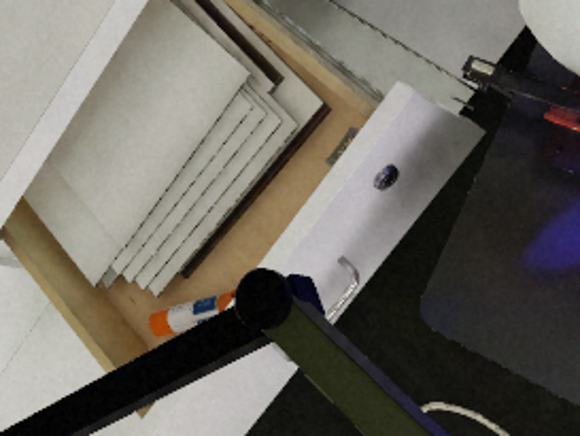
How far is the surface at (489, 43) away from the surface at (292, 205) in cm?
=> 63.3
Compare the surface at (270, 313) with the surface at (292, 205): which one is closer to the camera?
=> surface at (270, 313)
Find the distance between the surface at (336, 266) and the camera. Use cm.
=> 96.7
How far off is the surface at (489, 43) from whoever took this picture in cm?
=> 154.2
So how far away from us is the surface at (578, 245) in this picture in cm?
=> 79.6
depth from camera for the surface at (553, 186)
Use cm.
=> 81.2
